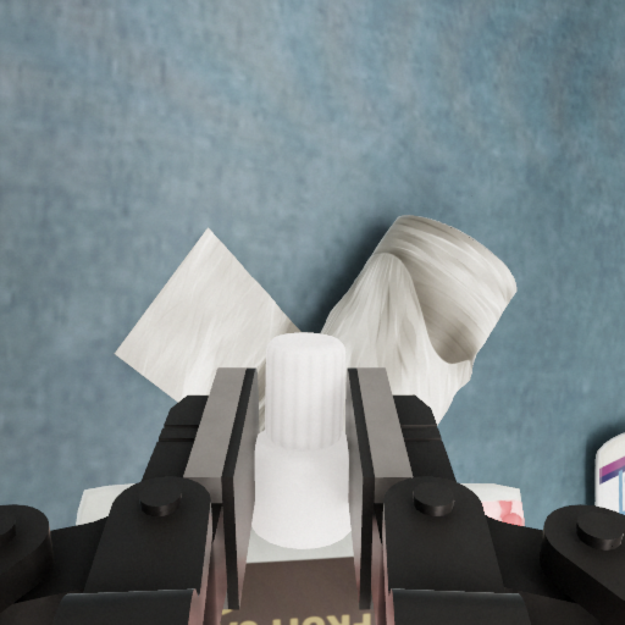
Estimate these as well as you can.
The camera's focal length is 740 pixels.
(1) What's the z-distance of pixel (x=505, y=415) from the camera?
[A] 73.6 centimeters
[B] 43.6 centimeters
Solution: [B] 43.6 centimeters
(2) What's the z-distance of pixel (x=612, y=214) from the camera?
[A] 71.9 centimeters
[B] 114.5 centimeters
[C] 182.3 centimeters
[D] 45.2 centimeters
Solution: [D] 45.2 centimeters
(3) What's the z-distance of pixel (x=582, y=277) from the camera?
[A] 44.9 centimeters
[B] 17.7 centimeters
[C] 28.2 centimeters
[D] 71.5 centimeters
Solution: [A] 44.9 centimeters
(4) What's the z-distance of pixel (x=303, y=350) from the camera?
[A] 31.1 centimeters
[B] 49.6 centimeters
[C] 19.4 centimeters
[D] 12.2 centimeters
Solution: [D] 12.2 centimeters
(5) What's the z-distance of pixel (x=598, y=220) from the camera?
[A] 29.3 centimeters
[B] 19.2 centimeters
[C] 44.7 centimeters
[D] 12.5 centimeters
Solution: [C] 44.7 centimeters
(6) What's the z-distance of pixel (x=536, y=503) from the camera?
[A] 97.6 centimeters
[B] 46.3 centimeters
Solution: [B] 46.3 centimeters
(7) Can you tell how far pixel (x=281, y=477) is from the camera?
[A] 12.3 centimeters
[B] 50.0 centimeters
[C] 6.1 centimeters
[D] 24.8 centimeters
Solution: [A] 12.3 centimeters
